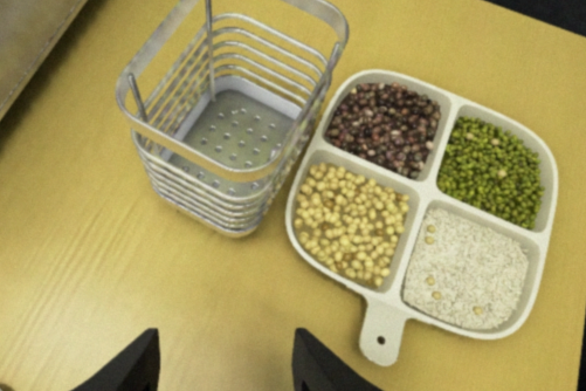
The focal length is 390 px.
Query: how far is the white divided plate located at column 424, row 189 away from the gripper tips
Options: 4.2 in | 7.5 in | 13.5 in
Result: 7.5 in
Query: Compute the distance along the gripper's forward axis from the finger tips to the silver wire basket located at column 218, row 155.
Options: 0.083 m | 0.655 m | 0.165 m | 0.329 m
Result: 0.165 m
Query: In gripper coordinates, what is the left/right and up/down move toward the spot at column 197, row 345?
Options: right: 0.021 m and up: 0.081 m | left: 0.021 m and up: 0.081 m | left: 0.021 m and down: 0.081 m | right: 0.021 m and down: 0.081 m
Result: left: 0.021 m and down: 0.081 m
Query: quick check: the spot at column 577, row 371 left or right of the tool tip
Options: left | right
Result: right
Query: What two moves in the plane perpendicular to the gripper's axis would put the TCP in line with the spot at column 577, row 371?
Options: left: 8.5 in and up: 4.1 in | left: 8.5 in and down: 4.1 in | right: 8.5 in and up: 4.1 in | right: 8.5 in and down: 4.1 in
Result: right: 8.5 in and down: 4.1 in
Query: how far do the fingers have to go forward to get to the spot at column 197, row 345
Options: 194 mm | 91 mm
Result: 91 mm
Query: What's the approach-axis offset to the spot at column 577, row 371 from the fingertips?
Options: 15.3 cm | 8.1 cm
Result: 8.1 cm
